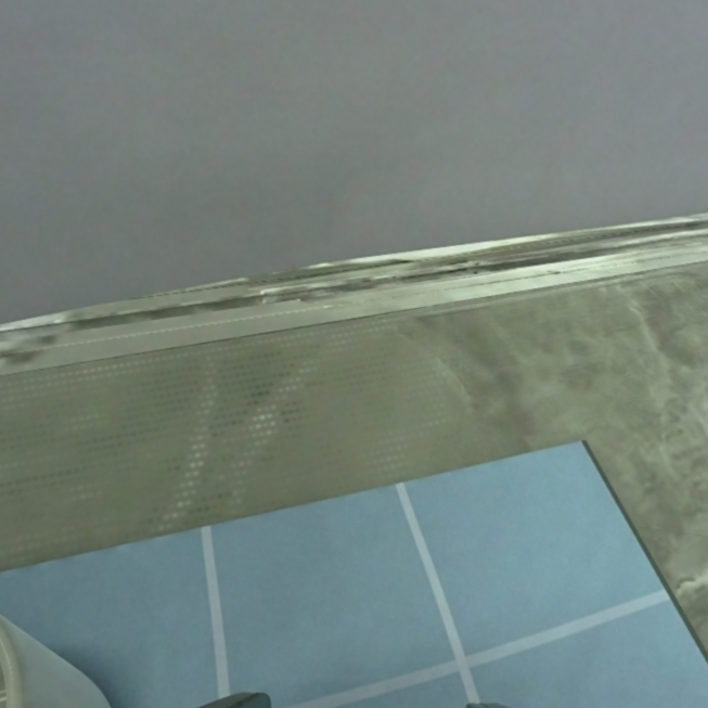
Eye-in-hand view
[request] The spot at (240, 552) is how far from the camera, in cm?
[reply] About 22.6cm.
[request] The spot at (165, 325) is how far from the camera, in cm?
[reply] About 30.8cm.
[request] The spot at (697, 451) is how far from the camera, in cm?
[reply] About 26.3cm.
